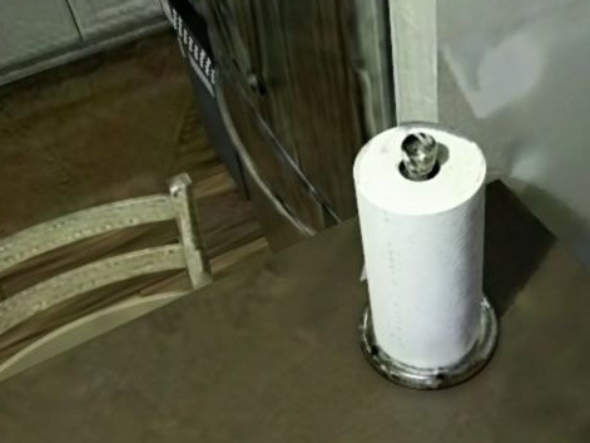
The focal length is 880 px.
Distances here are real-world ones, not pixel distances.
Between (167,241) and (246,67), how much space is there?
1060 millimetres

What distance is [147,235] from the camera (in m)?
2.603

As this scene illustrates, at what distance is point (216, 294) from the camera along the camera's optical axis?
124.2cm

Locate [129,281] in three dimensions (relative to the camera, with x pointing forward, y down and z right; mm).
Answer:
(2495, 163, -441)

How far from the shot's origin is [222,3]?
4.917 feet

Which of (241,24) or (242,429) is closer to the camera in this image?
(242,429)

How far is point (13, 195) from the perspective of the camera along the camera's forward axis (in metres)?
2.788

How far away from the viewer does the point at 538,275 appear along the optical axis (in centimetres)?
118.2

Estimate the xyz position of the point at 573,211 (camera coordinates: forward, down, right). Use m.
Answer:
(1.471, -0.018, 0.477)

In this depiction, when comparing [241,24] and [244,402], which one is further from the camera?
[241,24]

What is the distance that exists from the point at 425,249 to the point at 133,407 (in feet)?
1.474

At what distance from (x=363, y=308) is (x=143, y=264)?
411 millimetres

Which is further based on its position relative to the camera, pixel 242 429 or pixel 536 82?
pixel 536 82

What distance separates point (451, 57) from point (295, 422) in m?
0.494

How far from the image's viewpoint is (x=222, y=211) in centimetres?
262.7

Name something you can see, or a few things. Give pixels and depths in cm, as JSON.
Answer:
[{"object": "white paper towel roll", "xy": [437, 231], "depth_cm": 89.6}, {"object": "paper towel holder", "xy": [407, 374], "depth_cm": 108.5}]

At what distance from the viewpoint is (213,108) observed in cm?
250.5

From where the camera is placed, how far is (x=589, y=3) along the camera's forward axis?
1.148 m
